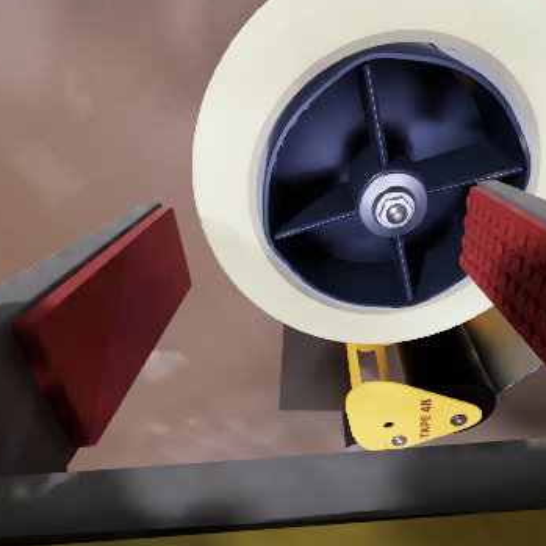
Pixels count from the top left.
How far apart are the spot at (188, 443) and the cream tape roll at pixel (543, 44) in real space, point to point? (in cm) ~30.1 cm
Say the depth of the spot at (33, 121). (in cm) Estimated at 18.7 cm.
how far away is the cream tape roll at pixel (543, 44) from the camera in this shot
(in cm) Its depth is about 8.6 cm.
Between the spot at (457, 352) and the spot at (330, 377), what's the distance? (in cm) Close to 5.5 cm.
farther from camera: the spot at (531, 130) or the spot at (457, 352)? The spot at (457, 352) is the farther one.
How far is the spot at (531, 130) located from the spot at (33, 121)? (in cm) About 18.8 cm.
